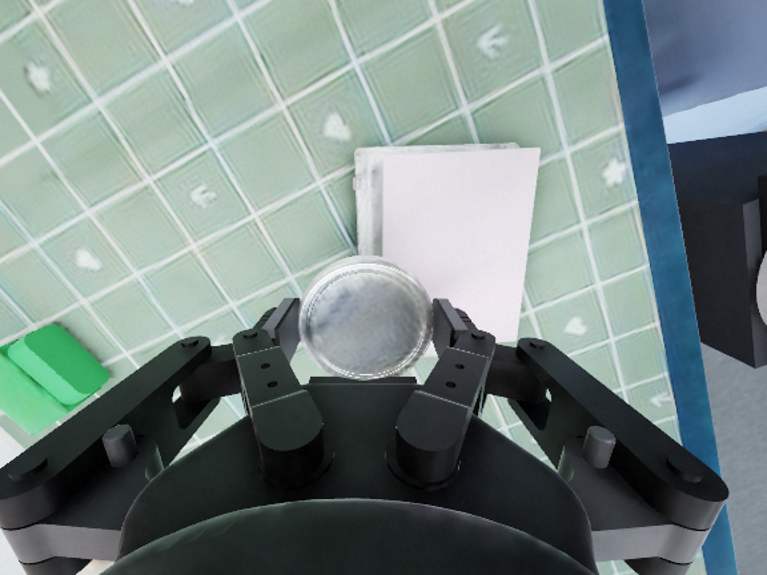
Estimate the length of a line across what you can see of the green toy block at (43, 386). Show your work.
Physical span ≈ 6.2 cm
Opposite edges: (10, 342), (65, 415)
Span in pixels = sqrt((65 - 10)^2 + (415 - 342)^2) = 91 px
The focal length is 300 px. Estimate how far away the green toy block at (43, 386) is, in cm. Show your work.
Distance from the camera = focal length * physical span / span in pixels = 300 * 6.2 / 91 = 20.4 cm
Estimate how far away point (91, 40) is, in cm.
17.1
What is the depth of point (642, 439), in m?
0.066
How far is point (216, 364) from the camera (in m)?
0.102
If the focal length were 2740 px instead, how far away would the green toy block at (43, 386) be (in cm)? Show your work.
Distance from the camera = focal length * physical span / span in pixels = 2740 * 6.2 / 91 = 186.7 cm
